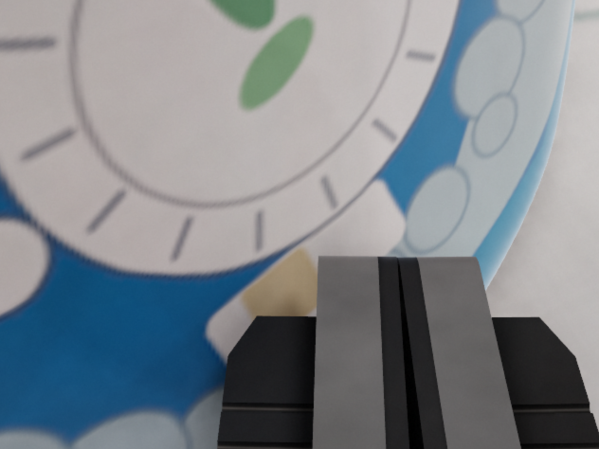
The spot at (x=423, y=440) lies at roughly 0.08 meters from the camera.
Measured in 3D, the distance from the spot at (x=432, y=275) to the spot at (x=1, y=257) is 0.04 meters.
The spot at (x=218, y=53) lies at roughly 0.08 meters from the camera.
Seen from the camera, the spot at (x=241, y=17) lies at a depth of 0.08 meters.
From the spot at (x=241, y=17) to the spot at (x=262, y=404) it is 0.03 meters.
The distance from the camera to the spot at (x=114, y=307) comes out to 0.09 meters.
